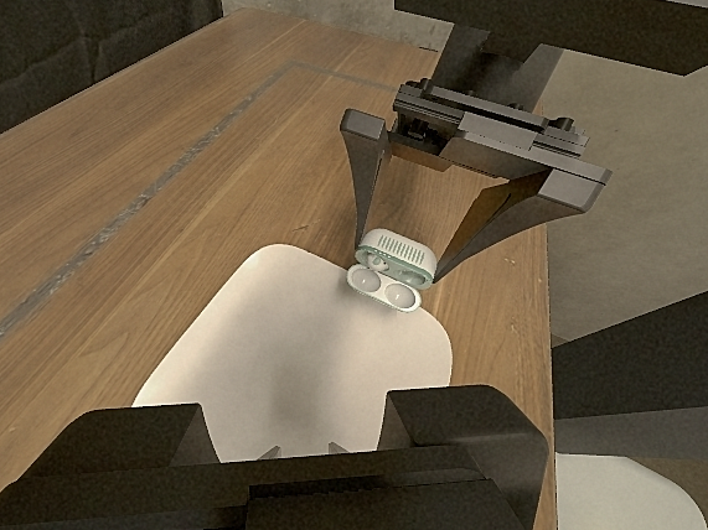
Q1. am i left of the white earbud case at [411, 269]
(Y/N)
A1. Y

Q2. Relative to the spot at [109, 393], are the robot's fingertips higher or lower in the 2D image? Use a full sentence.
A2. In the 2D image, the robot's fingertips appear lower than the spot at [109, 393].

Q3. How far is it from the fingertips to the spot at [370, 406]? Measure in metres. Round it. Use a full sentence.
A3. The spot at [370, 406] lies roughly 0.11 m from the fingertips.

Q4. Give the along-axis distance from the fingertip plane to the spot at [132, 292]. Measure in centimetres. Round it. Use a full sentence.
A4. Moving straight along its axis, the tool tip reaches the level of the spot at [132, 292] after 17 cm.

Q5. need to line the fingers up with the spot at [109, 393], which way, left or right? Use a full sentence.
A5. Compared with the jaws, the spot at [109, 393] is off to the left.

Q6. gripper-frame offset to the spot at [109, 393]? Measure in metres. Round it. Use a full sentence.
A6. Measured from the fingertips in the gripper's frame, the spot at [109, 393] lies 0.16 m to the left, 0.05 m down and 0.10 m forward.

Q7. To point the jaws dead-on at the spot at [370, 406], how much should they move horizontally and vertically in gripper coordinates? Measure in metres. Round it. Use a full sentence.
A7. The alignment correction needed for the spot at [370, 406] in the gripper's own frame is 0.05 m to the right and 0.05 m down.

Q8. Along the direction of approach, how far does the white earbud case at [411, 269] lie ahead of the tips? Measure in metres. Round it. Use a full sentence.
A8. The remaining forward travel before the fingers are even with the white earbud case at [411, 269] is 0.08 m.

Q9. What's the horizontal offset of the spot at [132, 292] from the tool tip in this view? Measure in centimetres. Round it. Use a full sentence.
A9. Seen from the wrist camera, the spot at [132, 292] is offset from the fingertips by 17 cm to the left.

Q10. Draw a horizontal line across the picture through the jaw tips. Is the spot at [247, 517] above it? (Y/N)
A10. N.

